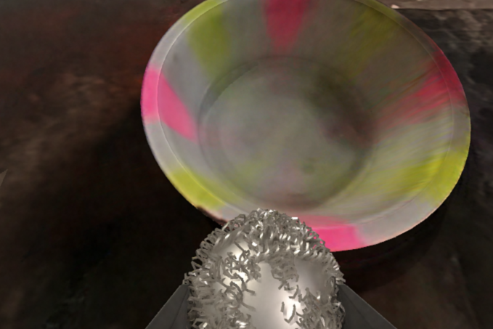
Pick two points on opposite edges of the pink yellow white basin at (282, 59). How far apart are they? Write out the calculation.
True size ≈ 30.8 cm
Opposite edges: (144, 74), (468, 150)
Size in pixels = √((468 − 144)² + (150 − 74)²) = 333 px
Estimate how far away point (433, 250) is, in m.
0.273
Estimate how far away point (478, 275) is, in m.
0.263
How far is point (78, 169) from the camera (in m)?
0.313
